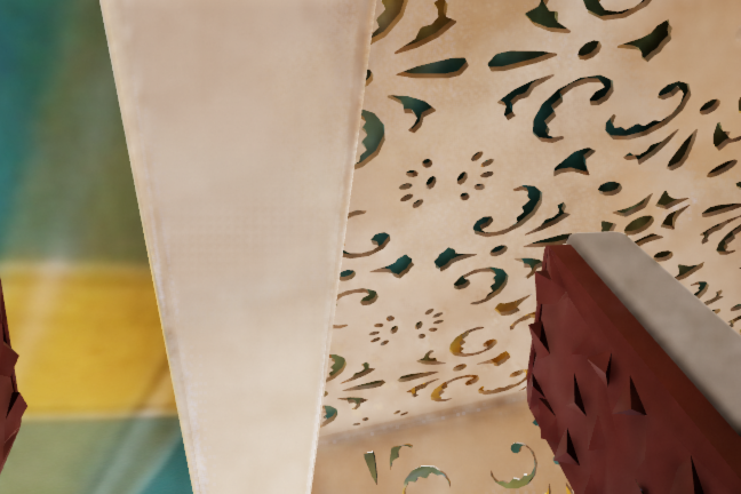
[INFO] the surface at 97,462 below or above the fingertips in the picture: below
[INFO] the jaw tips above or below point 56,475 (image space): above
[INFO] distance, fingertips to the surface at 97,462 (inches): 5
